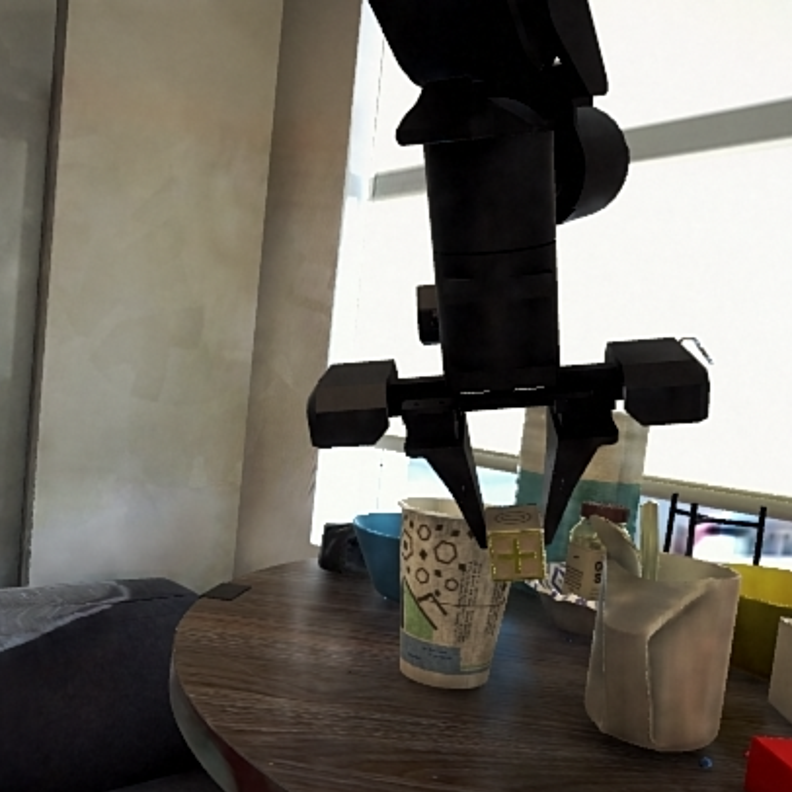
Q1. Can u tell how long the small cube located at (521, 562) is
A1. close to 1.6 in

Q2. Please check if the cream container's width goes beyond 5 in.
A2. No.

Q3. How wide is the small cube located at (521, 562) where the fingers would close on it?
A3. 1.1 in

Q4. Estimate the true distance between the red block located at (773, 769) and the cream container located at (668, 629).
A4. The distance is about 3.3 in.

